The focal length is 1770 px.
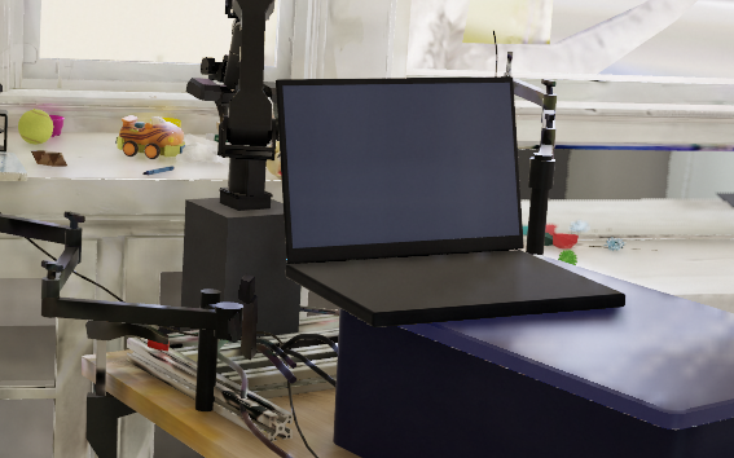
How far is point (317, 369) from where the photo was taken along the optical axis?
2504mm

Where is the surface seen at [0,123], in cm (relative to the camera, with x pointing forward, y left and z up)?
(332.1, 68.8, 19.8)

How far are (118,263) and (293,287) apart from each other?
1.224ft

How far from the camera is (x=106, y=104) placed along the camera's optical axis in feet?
10.948

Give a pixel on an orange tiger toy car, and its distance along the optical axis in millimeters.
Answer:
[171, 141], 3146 millimeters

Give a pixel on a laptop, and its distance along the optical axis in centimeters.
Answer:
(440,161), 245.9 centimeters

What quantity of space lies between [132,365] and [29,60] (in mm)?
900

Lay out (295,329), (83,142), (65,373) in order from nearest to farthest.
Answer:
1. (295,329)
2. (65,373)
3. (83,142)

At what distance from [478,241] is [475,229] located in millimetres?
17

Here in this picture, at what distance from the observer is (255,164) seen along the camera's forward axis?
9.099 feet

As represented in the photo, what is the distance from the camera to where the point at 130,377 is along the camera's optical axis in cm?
264.1

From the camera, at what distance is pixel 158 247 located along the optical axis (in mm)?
3017

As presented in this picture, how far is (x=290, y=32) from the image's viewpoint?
350.0cm

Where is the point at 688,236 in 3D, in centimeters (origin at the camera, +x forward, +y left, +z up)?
(381.1, -69.0, -1.5)

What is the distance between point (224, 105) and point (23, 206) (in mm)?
442

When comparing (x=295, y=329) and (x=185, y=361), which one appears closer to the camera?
(x=185, y=361)

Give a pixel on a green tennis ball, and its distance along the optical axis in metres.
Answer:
(39, 127), 3.184 metres

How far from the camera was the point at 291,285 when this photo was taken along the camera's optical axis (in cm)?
281.3

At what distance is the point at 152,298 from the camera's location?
3.033 metres

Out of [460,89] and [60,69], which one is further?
[60,69]
